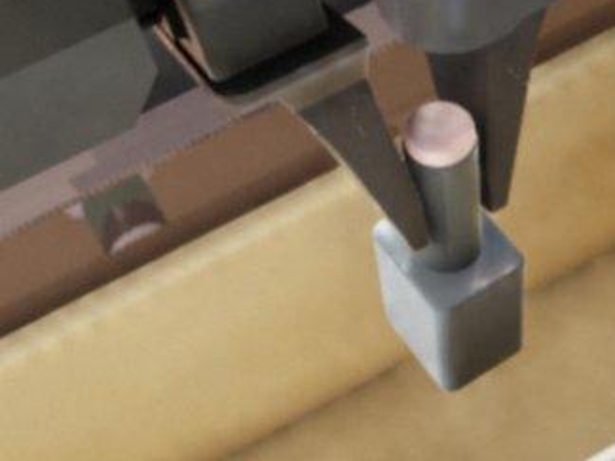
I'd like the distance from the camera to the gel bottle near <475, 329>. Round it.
30 cm

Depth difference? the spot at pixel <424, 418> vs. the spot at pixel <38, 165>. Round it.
23 cm

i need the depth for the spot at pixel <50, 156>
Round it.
20 cm

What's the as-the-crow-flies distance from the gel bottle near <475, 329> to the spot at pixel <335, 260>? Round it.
9 cm

